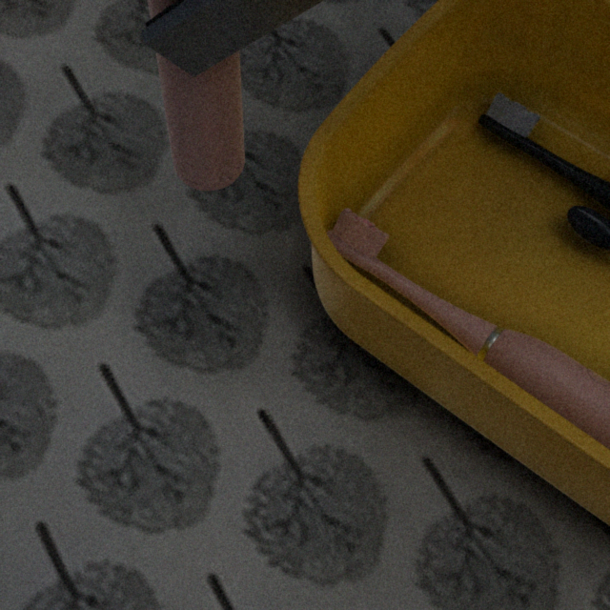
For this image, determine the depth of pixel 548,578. 381 millimeters
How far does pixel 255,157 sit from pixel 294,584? 175 millimeters
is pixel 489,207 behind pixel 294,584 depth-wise Yes
